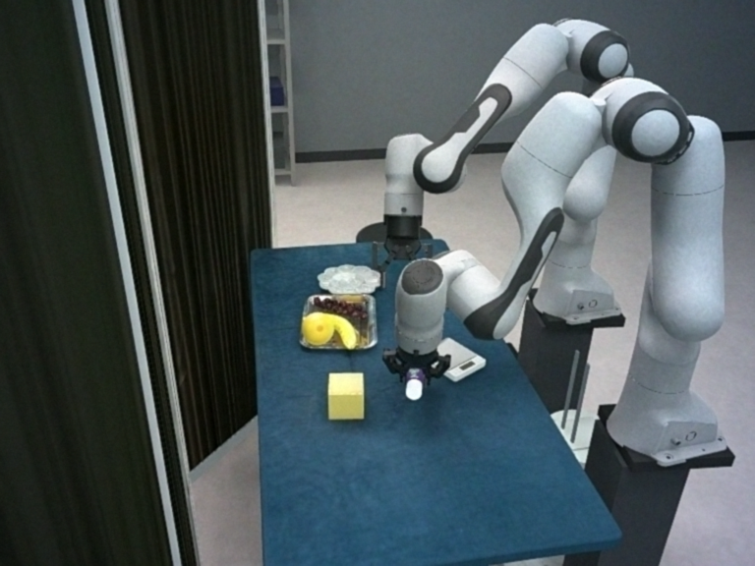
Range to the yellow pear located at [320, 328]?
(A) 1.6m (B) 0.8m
(A)
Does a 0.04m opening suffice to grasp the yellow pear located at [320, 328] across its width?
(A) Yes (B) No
(B)
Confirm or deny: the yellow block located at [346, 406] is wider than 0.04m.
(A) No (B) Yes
(B)
